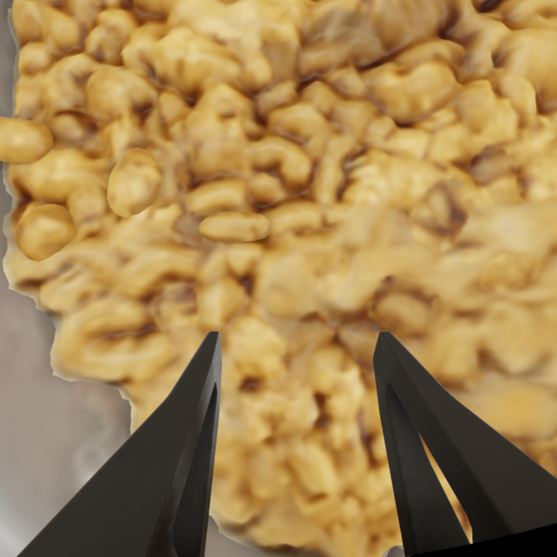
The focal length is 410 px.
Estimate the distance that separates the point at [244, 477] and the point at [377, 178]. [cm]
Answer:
That's roughly 15.6 cm.
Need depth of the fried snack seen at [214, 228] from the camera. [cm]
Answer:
It's about 19.8 cm away.
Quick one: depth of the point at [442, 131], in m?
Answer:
0.209 m.
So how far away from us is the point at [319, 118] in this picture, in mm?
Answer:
Close to 207 mm.
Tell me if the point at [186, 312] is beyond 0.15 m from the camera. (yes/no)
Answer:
Yes.
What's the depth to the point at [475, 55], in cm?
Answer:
21.4 cm, roughly.
